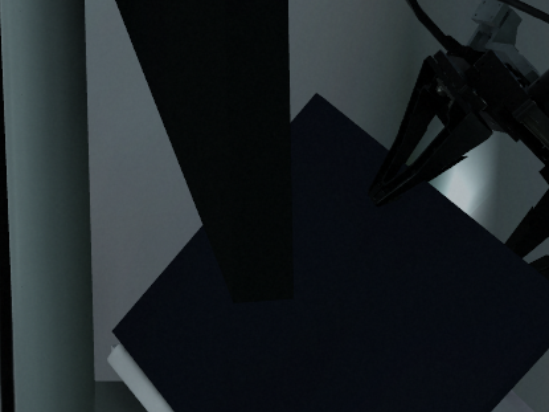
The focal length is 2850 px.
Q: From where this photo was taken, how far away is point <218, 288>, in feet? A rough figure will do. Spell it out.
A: Five feet.
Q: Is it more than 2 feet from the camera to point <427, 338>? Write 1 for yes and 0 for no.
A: 1
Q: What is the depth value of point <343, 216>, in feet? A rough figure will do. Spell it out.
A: Five feet.
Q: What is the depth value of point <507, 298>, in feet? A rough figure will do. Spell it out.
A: Five feet.
